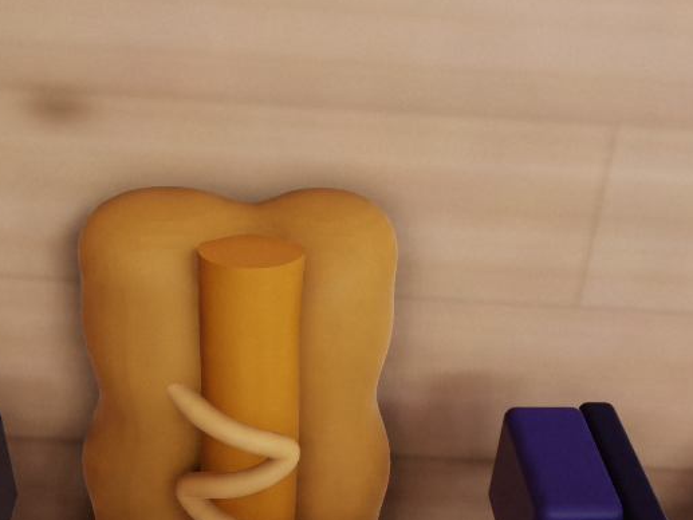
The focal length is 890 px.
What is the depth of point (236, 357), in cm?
13.1
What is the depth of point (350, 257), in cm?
13.3
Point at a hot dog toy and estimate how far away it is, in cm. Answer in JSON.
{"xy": [221, 497], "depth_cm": 13.8}
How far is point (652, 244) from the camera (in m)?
0.153
